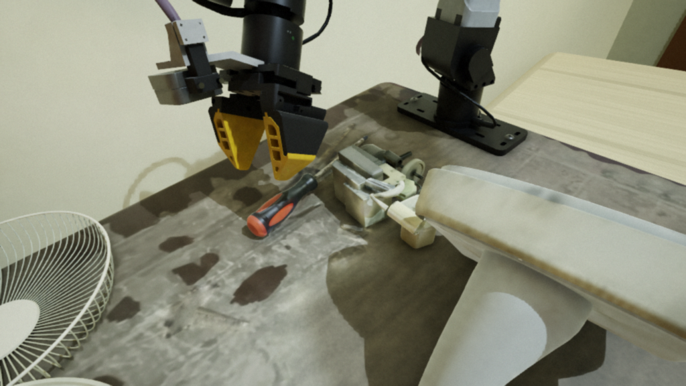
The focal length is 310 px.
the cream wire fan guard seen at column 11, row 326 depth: 11.7 inches
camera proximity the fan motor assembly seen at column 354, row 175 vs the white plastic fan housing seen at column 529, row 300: The white plastic fan housing
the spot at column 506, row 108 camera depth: 44.7 inches
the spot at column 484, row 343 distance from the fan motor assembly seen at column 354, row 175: 8.3 inches
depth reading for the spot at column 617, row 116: 40.7 inches
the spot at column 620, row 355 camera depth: 9.2 inches
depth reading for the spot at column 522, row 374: 9.1 inches
